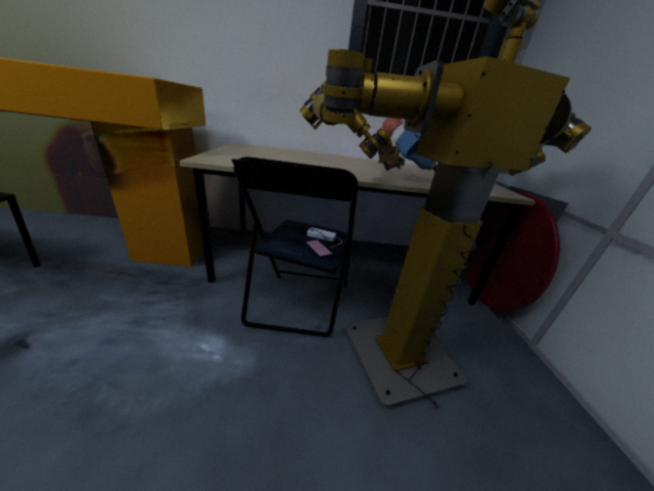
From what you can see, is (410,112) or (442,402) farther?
(442,402)

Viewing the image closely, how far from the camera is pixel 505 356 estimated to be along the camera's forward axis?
4.335ft

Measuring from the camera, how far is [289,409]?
0.967 meters

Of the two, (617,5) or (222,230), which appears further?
(222,230)

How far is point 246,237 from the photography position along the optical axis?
7.088 ft

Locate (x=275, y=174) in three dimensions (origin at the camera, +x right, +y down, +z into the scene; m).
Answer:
(-0.192, -0.264, 0.930)

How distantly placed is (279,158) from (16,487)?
1.618 m

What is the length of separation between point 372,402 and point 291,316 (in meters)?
0.590

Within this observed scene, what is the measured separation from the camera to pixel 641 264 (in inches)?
38.37

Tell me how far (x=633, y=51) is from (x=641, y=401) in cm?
141.9

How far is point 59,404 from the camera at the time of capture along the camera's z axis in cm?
89.5

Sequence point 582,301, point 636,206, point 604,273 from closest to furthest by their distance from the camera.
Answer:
1. point 636,206
2. point 604,273
3. point 582,301

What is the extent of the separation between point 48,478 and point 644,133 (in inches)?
93.73

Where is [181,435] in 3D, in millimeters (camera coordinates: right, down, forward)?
(-498, 648, 855)

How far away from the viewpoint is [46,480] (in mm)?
723

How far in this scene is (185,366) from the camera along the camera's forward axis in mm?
1073

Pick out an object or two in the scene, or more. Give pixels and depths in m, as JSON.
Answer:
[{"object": "black chair", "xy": [285, 248], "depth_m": 1.207}]

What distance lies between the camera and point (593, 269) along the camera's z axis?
1.137 m
